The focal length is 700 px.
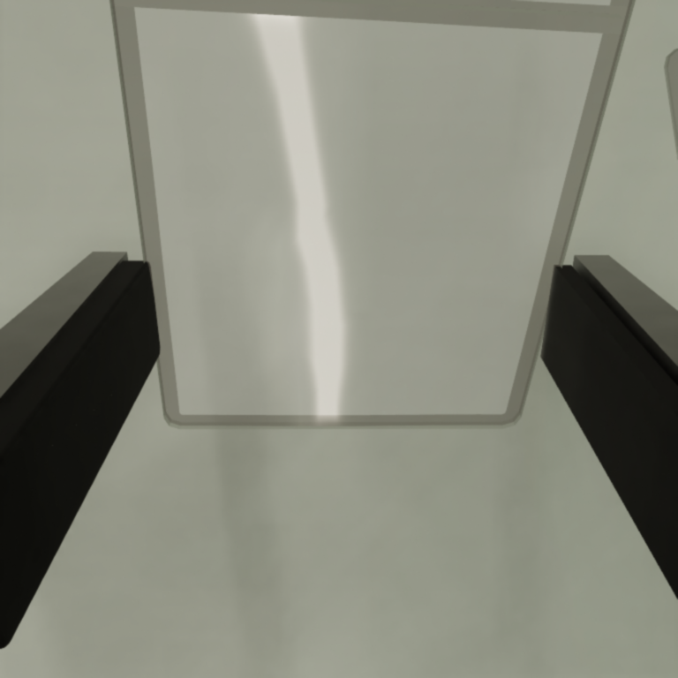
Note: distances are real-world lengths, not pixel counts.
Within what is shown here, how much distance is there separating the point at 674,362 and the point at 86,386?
0.050 meters

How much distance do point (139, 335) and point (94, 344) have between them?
0.015 m

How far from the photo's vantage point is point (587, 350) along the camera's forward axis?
0.070 metres

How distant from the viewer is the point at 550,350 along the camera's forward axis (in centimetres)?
8.2

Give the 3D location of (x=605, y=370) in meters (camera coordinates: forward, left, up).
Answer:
(0.065, -0.025, -0.003)

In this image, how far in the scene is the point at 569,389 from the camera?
7.5 centimetres

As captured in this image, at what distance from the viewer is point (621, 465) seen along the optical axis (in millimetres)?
61

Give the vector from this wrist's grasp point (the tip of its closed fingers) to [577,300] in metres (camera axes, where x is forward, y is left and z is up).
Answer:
(-0.011, -0.024, 0.000)

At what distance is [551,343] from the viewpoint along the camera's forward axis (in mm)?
82

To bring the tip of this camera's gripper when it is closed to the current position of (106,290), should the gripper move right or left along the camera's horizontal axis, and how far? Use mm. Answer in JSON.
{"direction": "left", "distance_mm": 26}

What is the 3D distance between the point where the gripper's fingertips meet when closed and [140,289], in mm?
24

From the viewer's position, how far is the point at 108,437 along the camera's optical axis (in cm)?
6.7

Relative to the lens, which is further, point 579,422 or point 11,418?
point 579,422

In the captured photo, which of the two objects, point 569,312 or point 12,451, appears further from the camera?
point 569,312

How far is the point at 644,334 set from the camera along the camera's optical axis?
0.208 ft

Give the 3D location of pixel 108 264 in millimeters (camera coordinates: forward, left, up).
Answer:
(78, 26, 8)

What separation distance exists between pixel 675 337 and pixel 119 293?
54 millimetres

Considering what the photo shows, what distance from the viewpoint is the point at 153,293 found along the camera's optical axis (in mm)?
83

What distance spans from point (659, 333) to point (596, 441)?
0.012 metres

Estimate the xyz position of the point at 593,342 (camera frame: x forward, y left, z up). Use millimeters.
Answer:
(68, -25, 0)

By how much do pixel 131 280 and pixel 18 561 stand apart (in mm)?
35

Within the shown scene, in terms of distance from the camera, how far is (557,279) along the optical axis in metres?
0.080
